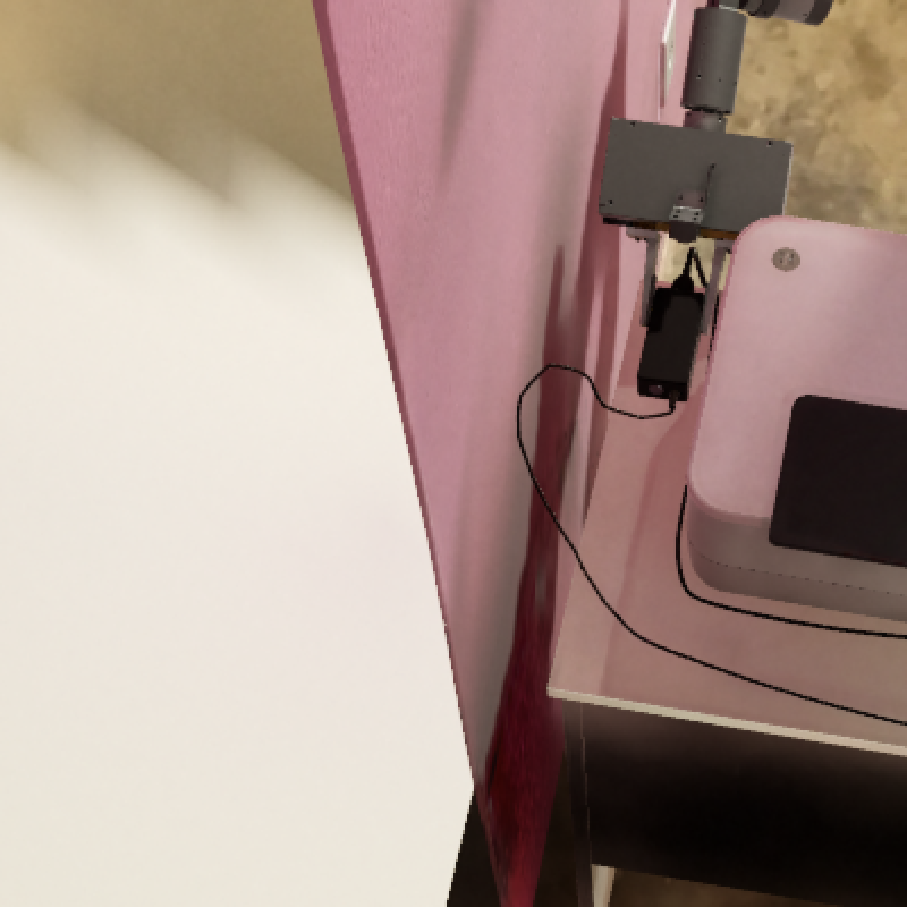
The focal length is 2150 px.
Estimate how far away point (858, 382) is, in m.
1.683
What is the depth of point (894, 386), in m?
1.682
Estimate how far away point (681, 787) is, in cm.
185.8
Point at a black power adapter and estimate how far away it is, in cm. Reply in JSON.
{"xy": [679, 323], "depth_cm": 183.6}
